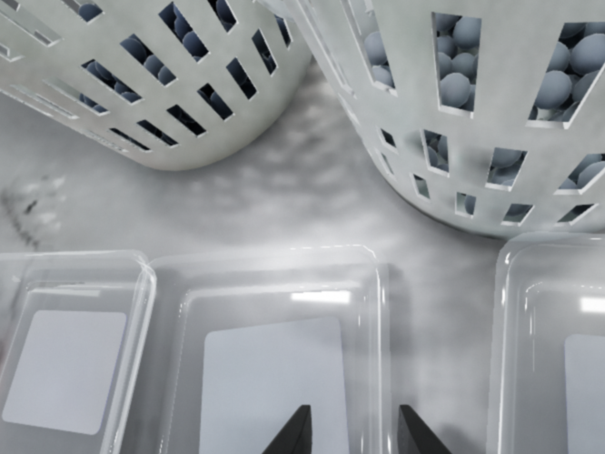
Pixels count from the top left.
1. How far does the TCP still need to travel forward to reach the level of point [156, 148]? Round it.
Estimated 10 centimetres.
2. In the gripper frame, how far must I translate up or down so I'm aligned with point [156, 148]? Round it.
The gripper should go 8 centimetres up.
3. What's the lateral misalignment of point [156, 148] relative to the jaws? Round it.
Should be 10 centimetres to the left.
